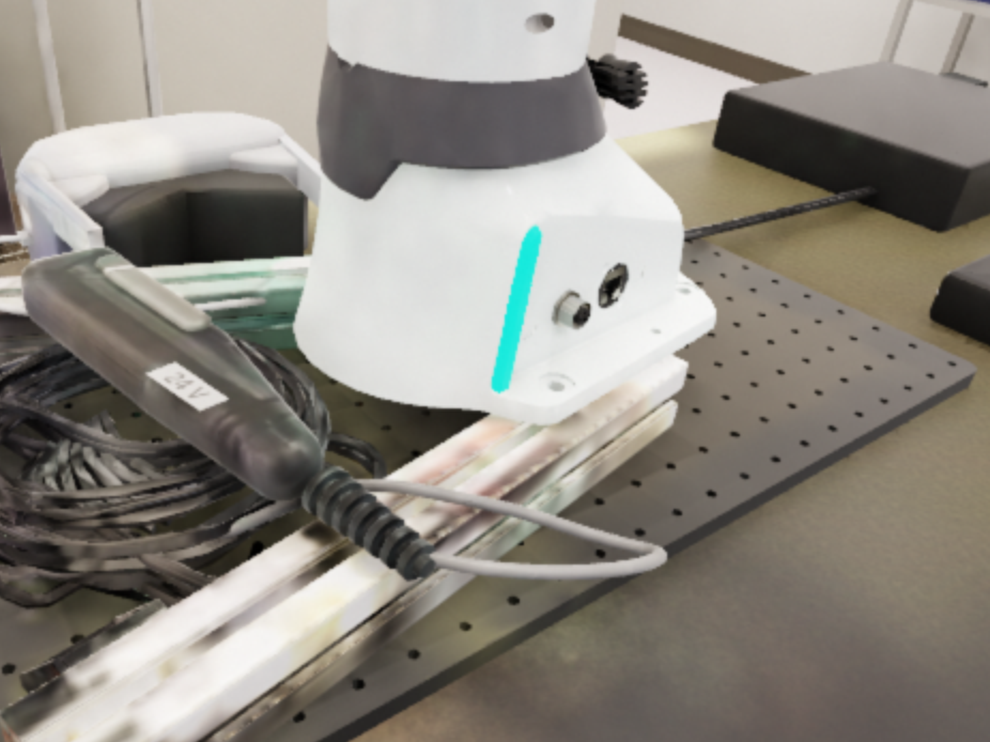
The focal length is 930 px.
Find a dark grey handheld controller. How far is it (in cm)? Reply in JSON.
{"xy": [101, 298], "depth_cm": 41.8}
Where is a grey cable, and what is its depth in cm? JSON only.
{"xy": [527, 572], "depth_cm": 31.4}
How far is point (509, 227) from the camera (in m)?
0.38
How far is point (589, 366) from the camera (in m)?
0.43
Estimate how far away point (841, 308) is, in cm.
61.5
